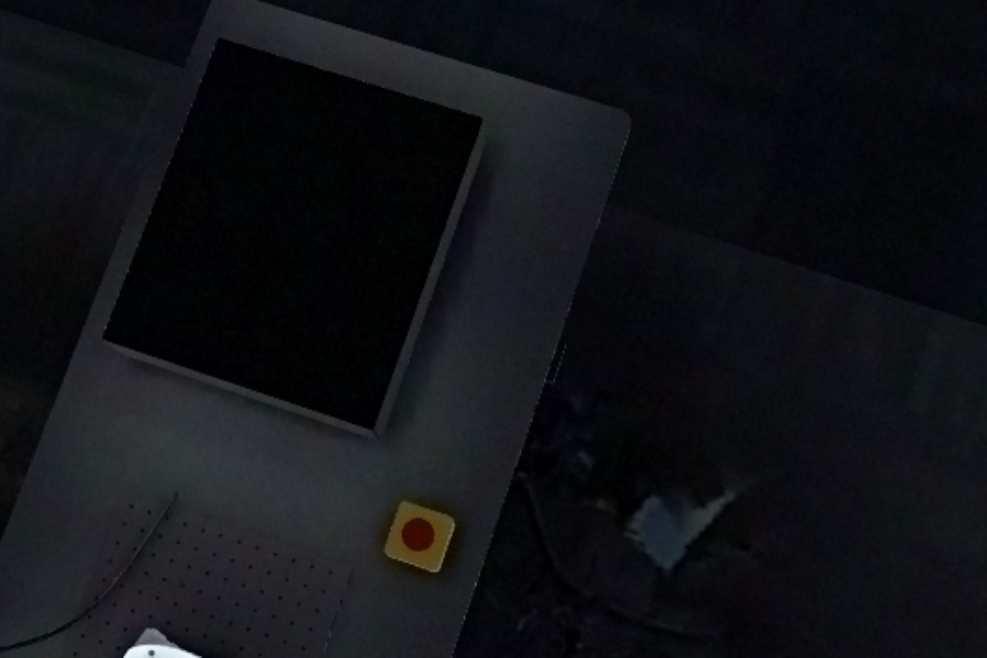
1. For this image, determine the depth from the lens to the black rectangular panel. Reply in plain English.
154 centimeters or so.
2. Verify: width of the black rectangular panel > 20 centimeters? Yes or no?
yes
